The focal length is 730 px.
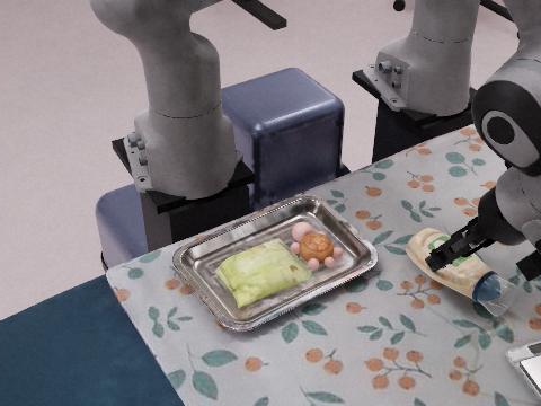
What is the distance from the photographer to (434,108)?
1324 mm

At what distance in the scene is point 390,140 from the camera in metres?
1.43

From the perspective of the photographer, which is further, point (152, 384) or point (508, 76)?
point (152, 384)

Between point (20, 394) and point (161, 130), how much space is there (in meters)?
0.42

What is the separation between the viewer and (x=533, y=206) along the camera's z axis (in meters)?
0.79

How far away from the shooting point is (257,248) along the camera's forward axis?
105.0cm

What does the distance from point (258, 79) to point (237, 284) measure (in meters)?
0.54

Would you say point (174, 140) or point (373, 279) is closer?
point (373, 279)

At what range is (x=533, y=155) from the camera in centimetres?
73.9

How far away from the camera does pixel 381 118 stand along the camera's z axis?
143.2 centimetres

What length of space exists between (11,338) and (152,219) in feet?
1.17

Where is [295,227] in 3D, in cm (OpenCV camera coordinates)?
(3.7, 3.5, 105.8)

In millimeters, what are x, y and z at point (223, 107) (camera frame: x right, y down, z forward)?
(-87, -178, 1358)

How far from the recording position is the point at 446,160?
4.061 ft

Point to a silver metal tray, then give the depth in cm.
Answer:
(308,208), 112.5 cm

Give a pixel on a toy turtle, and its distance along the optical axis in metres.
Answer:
(310, 250), 1.027 metres

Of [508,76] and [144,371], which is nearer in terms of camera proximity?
[508,76]

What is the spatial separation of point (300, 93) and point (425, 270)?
1.640 feet

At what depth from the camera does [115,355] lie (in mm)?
915

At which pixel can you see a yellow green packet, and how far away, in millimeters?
[257, 279], 999 millimeters
